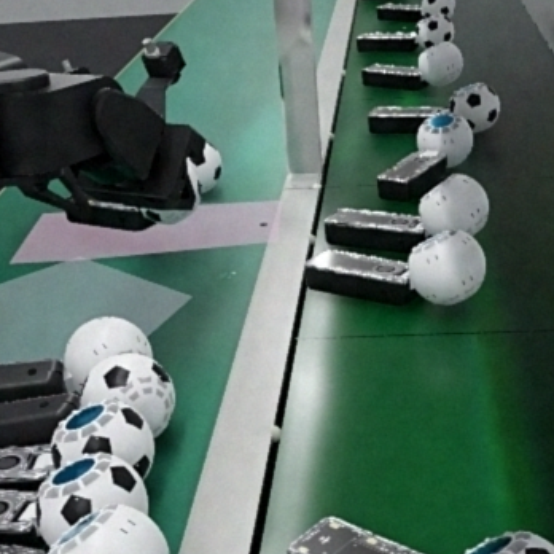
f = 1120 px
Q: How far away from the viewer does pixel <188, 479> sit? A rough figure will do.
A: 75 cm
Q: Find the real distance, not the image one, between pixel <495, 435> and pixel <188, 479>. A rough figure will do.
A: 21 cm
Q: depth of pixel <142, 276> relative to pixel <190, 499>, how much more
A rough figure will do.
A: 37 cm
Q: i need the depth for pixel <10, 113>
A rough figure will do.
A: 81 cm
Q: I need the actual distance from pixel <96, 113> to pixel <142, 276>, not the on-screen one. A rough figure will do.
A: 27 cm
Q: For this image, determine the depth of pixel <462, 444>. A rough figure will do.
A: 76 cm
Q: Let me know whether pixel <495, 435> is farther from the camera than 200 cm. Write 1 for yes and 0 for no.
A: 0
